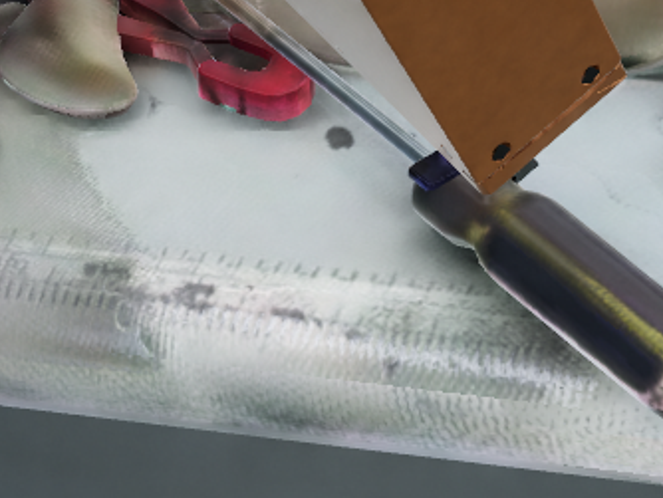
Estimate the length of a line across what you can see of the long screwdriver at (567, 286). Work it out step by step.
Real span ~ 2.8 cm
Edge pixels: (540, 319), (605, 242)
Span in the image = sqrt((605 - 540)**2 + (319 - 242)**2) = 101 px
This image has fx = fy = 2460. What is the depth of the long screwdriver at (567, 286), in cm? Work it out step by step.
Depth = focal length * real span / span in the image = 2460 * 2.8 / 101 = 68.2 cm
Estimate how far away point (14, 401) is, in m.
0.715
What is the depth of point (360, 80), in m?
0.765
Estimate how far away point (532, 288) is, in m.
0.679
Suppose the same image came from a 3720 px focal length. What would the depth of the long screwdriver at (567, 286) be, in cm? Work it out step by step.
Depth = focal length * real span / span in the image = 3720 * 2.8 / 101 = 103.1 cm
